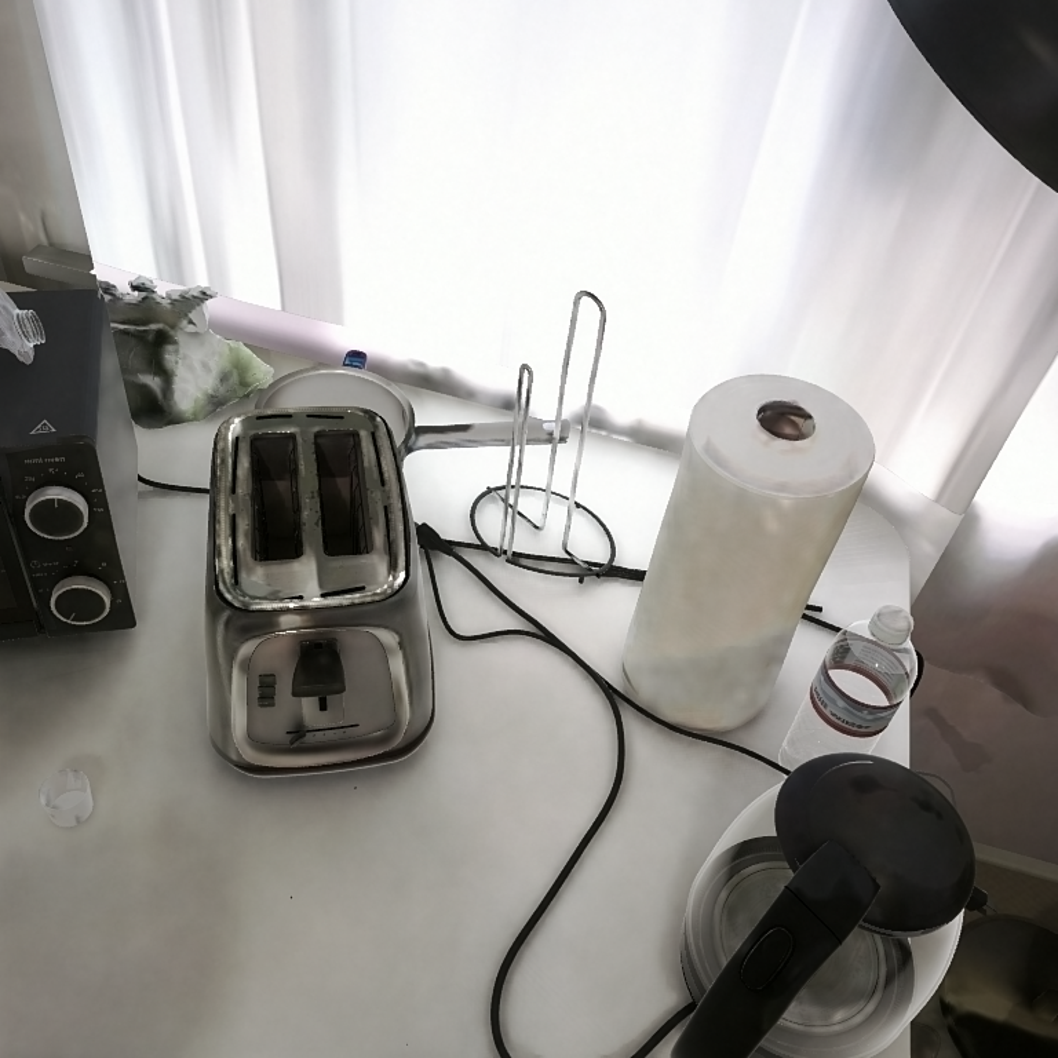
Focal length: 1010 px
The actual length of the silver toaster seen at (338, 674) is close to 11 inches.
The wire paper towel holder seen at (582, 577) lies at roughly 38 inches from the camera.
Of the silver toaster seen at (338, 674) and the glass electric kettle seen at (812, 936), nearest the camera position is the glass electric kettle.
